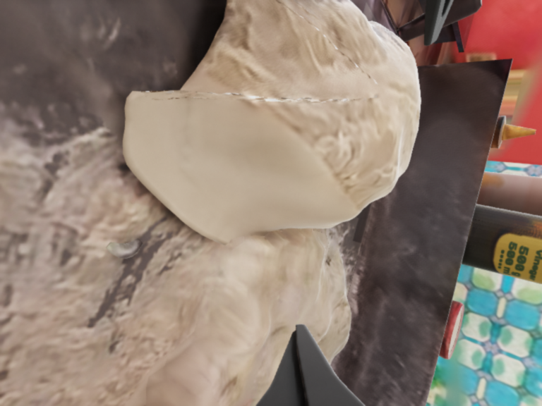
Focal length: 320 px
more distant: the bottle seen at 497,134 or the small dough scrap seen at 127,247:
bottle
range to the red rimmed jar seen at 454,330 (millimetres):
408
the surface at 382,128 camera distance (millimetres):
217
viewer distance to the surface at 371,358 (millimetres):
429
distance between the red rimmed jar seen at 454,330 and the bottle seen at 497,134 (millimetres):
251
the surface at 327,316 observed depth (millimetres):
338
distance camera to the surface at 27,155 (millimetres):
150
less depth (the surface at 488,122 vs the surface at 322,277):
surface at 322,277
